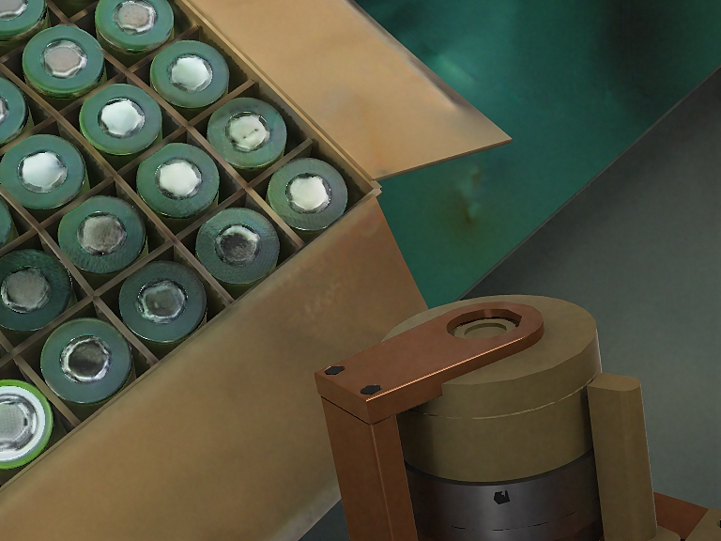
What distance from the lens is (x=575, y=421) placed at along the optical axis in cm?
24.7

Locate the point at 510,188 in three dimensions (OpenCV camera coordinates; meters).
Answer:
(0.091, -0.050, 0.596)

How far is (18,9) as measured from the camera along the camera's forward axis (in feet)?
1.349

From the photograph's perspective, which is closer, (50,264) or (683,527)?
(683,527)

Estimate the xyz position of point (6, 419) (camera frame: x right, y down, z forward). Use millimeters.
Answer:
(-127, 54, 352)

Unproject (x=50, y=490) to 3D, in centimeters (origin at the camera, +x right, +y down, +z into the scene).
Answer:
(-10.9, 7.7, 34.3)

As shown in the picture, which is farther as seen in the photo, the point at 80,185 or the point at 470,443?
the point at 80,185

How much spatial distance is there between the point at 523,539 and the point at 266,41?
25.9 centimetres

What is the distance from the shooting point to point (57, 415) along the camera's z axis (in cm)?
38.3

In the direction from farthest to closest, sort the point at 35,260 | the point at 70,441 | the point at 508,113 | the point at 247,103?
the point at 508,113
the point at 247,103
the point at 35,260
the point at 70,441

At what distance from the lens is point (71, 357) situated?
14.33 inches

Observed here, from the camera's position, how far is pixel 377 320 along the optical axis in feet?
1.341

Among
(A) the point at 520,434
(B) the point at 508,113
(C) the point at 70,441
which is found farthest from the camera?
(B) the point at 508,113

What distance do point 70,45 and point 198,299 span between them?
4.91 inches

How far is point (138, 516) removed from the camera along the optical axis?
35.9cm

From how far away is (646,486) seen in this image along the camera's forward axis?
9.71 inches

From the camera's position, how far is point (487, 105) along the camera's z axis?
0.614 meters

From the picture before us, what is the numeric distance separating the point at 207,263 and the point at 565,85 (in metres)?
0.332

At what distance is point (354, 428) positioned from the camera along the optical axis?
0.798ft

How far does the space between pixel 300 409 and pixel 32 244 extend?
0.124m

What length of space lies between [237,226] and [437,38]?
0.285m

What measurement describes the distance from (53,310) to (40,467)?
60 mm

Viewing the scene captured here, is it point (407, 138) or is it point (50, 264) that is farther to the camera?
point (407, 138)
